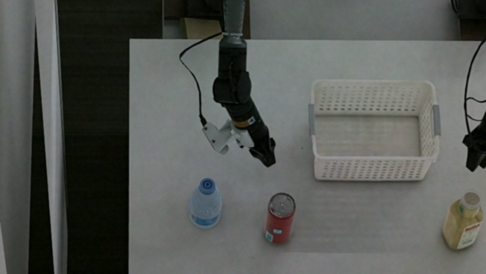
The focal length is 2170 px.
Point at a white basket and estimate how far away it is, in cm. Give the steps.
Location: (374, 143)
Endpoints: (309, 129), (440, 129)
Apparent size = 440 - 309 = 131 px
Real size ≈ 27.4 cm
Distance = focal length * real size / apparent size = 2170 * 27.4 / 131 = 453.9 cm
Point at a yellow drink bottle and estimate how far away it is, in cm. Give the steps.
Location: (461, 233)
Endpoints: (446, 218), (478, 231)
Apparent size = sqrt((478 - 446)^2 + (231 - 218)^2) = 35 px
Real size ≈ 7.1 cm
Distance = focal length * real size / apparent size = 2170 * 7.1 / 35 = 440.2 cm
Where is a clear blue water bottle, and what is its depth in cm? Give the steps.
Location: (206, 207)
Endpoints: (189, 205), (221, 207)
Apparent size = sqrt((221 - 189)^2 + (207 - 205)^2) = 32 px
Real size ≈ 6.5 cm
Distance = focal length * real size / apparent size = 2170 * 6.5 / 32 = 440.8 cm
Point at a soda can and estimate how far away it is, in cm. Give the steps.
Location: (278, 208)
Endpoints: (266, 215), (294, 220)
Apparent size = sqrt((294 - 266)^2 + (220 - 215)^2) = 28 px
Real size ≈ 5.7 cm
Distance = focal length * real size / apparent size = 2170 * 5.7 / 28 = 441.8 cm
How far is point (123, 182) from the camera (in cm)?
536.9
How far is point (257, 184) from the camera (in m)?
4.592
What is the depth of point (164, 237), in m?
4.522
